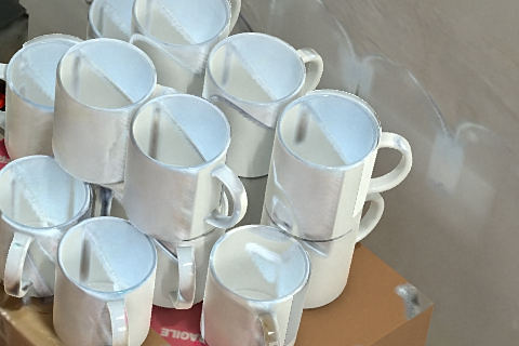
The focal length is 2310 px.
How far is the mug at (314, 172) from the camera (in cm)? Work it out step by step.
Real size: about 12.2 cm
Edge pixels: (270, 217), (375, 112)
Size in pixels = sqrt((375 - 270)^2 + (217 - 112)^2) = 148 px
Depth = focal length * real size / size in pixels = 2310 * 12.2 / 148 = 190.4 cm
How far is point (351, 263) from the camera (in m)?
1.999
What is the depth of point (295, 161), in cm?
182.5
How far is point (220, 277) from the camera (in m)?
1.927
